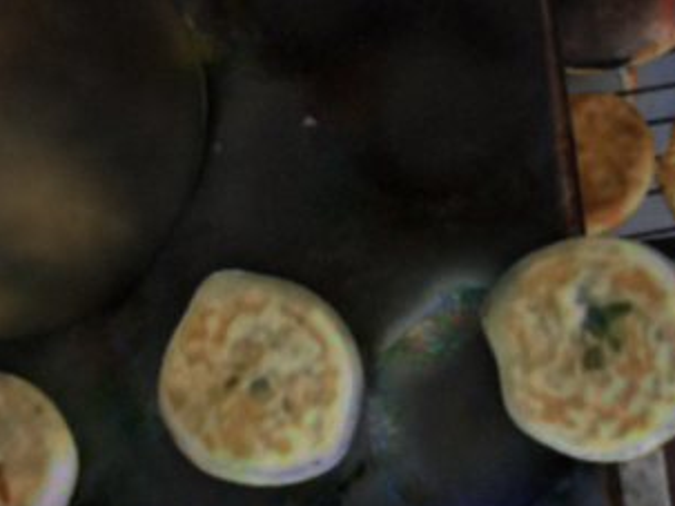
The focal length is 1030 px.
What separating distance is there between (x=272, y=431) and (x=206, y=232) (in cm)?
13.4

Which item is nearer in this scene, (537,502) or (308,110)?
(537,502)

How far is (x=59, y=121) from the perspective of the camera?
1.589 ft

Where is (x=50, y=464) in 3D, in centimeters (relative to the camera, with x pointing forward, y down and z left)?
(61.9, 12.7, 17.2)

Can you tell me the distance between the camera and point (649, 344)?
54.1 centimetres

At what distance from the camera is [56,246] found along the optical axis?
541mm

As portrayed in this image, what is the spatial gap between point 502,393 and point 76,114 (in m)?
0.268

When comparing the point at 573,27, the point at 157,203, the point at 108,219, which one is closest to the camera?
the point at 108,219

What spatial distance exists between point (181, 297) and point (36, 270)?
112mm

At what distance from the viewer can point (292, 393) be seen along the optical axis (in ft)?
1.923

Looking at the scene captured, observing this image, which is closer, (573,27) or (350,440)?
(350,440)

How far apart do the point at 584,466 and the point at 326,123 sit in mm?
255

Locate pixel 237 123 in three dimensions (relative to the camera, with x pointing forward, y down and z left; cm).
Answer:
(64.7, -8.0, 6.2)

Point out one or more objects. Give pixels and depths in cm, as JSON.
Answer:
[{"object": "pale pie", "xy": [235, 413], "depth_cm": 59.3}]

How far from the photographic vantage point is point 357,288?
2.007 ft

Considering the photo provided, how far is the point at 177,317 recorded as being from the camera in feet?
2.090

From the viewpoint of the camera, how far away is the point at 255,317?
599 millimetres

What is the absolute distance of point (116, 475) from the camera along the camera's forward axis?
0.631m
